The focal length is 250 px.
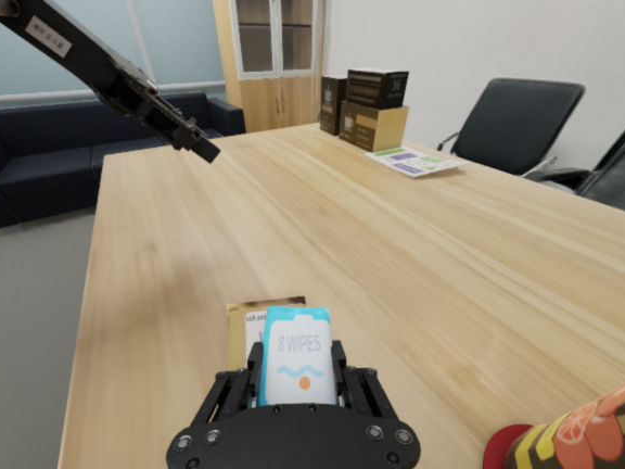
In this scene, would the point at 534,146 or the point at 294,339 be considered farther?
the point at 534,146

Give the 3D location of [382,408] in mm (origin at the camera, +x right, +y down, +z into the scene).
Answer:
(30, 76, 112)

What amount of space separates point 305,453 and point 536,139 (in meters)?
1.583

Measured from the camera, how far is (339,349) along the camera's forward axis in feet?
0.510

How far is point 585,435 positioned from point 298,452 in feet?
0.441

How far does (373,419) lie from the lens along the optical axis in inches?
3.97

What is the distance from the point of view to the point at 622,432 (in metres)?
0.108

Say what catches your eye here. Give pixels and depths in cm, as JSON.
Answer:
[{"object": "white printed leaflet", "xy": [408, 163], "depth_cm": 59.7}, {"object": "black box", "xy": [385, 90], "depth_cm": 58.0}, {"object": "brown tea box", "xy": [361, 132], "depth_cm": 66.6}]

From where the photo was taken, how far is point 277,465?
83mm

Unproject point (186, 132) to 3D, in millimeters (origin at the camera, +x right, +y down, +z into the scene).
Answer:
(-94, -74, 183)

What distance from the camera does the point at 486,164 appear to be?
53.69 inches

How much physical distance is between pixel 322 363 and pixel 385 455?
63mm

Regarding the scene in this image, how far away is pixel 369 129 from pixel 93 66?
1.892 ft

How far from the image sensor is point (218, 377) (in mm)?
129

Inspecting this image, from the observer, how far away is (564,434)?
132 mm

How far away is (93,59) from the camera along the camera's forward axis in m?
0.157

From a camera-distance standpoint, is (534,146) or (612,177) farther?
(534,146)
